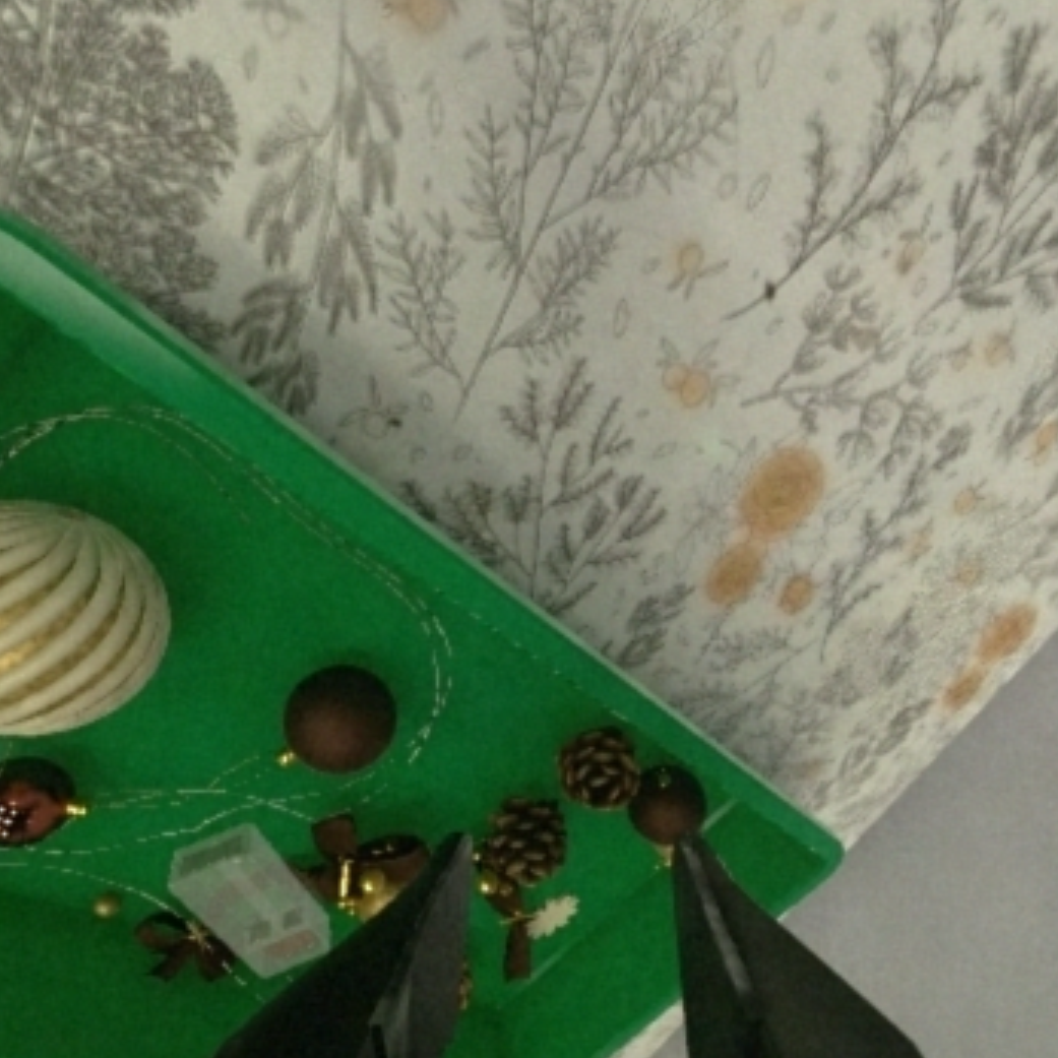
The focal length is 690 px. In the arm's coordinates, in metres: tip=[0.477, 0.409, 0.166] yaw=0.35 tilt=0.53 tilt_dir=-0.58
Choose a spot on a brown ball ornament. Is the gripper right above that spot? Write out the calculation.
Brown ball ornament: at (327, 730)
Going straight down, the gripper lands at: (476, 625)
Error right in the image ≈ -0.059 m
Error up in the image ≈ -0.006 m
Image right, in the arm's axes = (cos(yaw), sin(yaw)) = (cos(0.35), sin(0.35)) = (0.939, 0.343)
Image up, in the arm's axes = (-sin(yaw), cos(yaw)) = (-0.343, 0.939)
Move = error right · image right + error up · image up = -0.059 · (0.939, 0.343) + (-0.006) · (-0.343, 0.939) = (-0.053, -0.026) m
Target = tip + move = (0.477, 0.409) + (-0.053, -0.026) = (0.424, 0.383) m
Length of the move = √((-0.053)² + (-0.026)²) = 0.059 m
Lined up (within 0.02 m)? 0.059 ≥ 0.02, so no
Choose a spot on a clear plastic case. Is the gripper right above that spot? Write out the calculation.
Clear plastic case: at (211, 867)
Going straight down, the gripper lands at: (476, 625)
Error right in the image ≈ -0.116 m
Error up in the image ≈ -0.075 m
Image right, in the arm's axes = (cos(yaw), sin(yaw)) = (cos(0.35), sin(0.35)) = (0.939, 0.343)
Image up, in the arm's axes = (-sin(yaw), cos(yaw)) = (-0.343, 0.939)
Move = error right · image right + error up · image up = -0.116 · (0.939, 0.343) + (-0.075) · (-0.343, 0.939) = (-0.083, -0.110) m
Target = tip + move = (0.477, 0.409) + (-0.083, -0.110) = (0.394, 0.299) m
Length of the move = √((-0.083)² + (-0.110)²) = 0.138 m
Lined up (within 0.02 m)? 0.138 ≥ 0.02, so no
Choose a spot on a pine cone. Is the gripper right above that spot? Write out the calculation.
Pine cone: at (605, 754)
Going straight down, the gripper lands at: (476, 625)
Error right in the image ≈ 0.045 m
Error up in the image ≈ -0.059 m
Image right, in the arm's axes = (cos(yaw), sin(yaw)) = (cos(0.35), sin(0.35)) = (0.939, 0.343)
Image up, in the arm's axes = (-sin(yaw), cos(yaw)) = (-0.343, 0.939)
Move = error right · image right + error up · image up = 0.045 · (0.939, 0.343) + (-0.059) · (-0.343, 0.939) = (0.062, -0.040) m
Target = tip + move = (0.477, 0.409) + (0.062, -0.040) = (0.539, 0.369) m
Length of the move = √(0.062² + (-0.040)²) = 0.074 m
Lined up (within 0.02 m)? 0.074 ≥ 0.02, so no
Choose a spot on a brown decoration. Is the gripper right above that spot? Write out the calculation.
Brown decoration: at (513, 861)
Going straight down, the gripper lands at: (476, 625)
Error right in the image ≈ 0.000 m
Error up in the image ≈ -0.103 m
Image right, in the arm's axes = (cos(yaw), sin(yaw)) = (cos(0.35), sin(0.35)) = (0.939, 0.343)
Image up, in the arm's axes = (-sin(yaw), cos(yaw)) = (-0.343, 0.939)
Move = error right · image right + error up · image up = 0.000 · (0.939, 0.343) + (-0.103) · (-0.343, 0.939) = (0.035, -0.097) m
Target = tip + move = (0.477, 0.409) + (0.035, -0.097) = (0.512, 0.312) m
Length of the move = √(0.035² + (-0.097)²) = 0.103 m
Lined up (within 0.02 m)? 0.103 ≥ 0.02, so no
